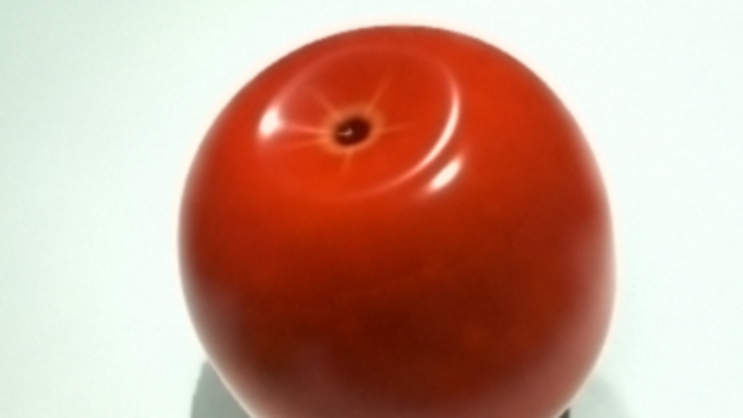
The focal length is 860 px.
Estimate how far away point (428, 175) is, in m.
0.118
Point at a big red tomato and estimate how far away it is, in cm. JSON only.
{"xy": [358, 203], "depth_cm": 11.8}
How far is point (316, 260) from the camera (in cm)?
11.8
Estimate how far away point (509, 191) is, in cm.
12.1
